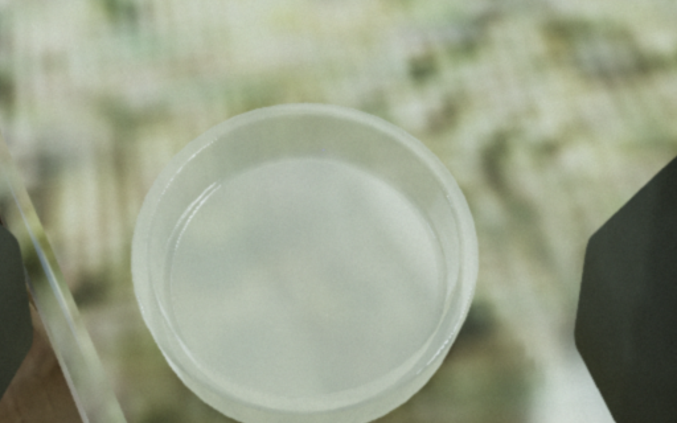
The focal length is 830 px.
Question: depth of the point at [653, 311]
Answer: The image puts the point at [653, 311] at a depth of 0.06 metres.

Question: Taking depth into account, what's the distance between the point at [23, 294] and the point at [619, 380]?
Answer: From the point at [23, 294] to the point at [619, 380] it is 0.06 metres.

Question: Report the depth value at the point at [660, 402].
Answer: The range from the camera to the point at [660, 402] is 0.06 metres.

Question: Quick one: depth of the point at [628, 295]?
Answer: The point at [628, 295] has a depth from the camera of 0.07 metres.

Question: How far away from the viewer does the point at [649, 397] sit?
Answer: The camera is separated from the point at [649, 397] by 0.07 metres.

